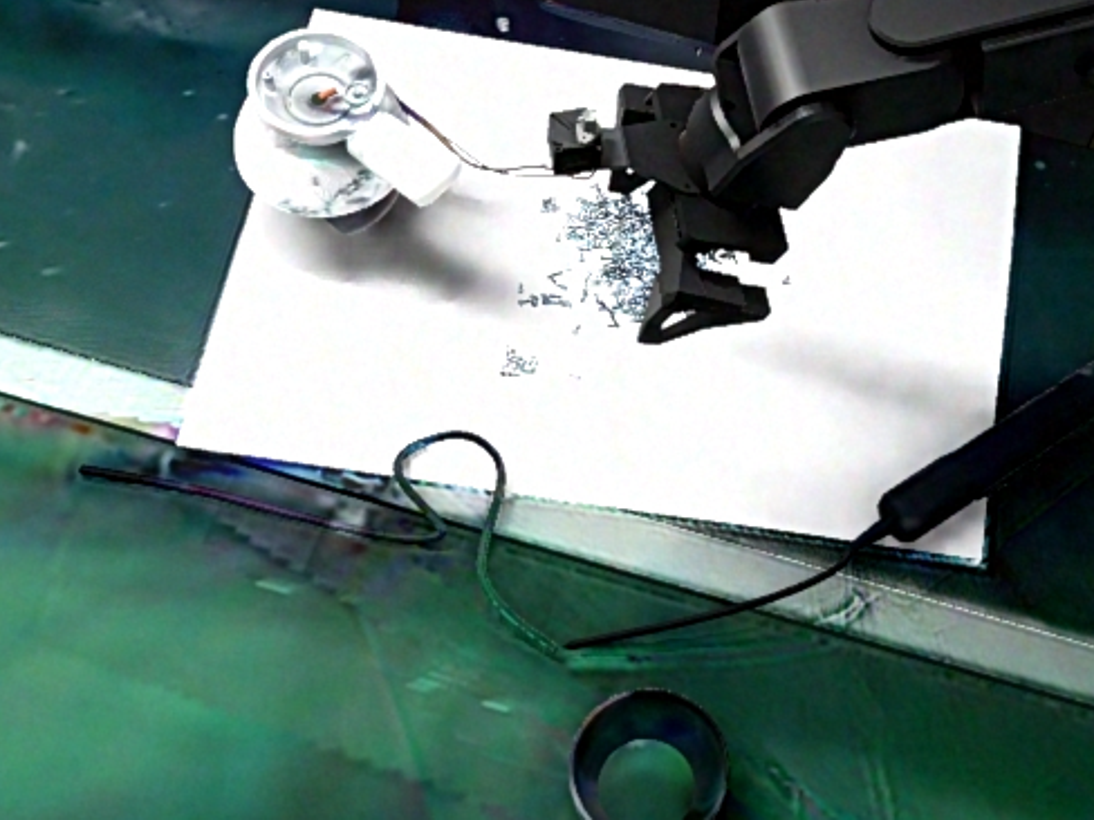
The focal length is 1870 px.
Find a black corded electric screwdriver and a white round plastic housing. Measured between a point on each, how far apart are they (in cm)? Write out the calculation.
Black corded electric screwdriver: pixel (920, 507), depth ~ 112.1 cm
White round plastic housing: pixel (328, 70), depth ~ 115.7 cm
Difference across the image ~ 44.9 cm
Depth difference = 115.7 - 112.1 = 3.6 cm
Total distance = sqrt(difference across the image**2 + depth difference**2) = sqrt(44.9**2 + 3.6**2) = 45.0 cm
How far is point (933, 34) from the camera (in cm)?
92.0
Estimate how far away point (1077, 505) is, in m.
1.173
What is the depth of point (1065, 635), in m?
1.122
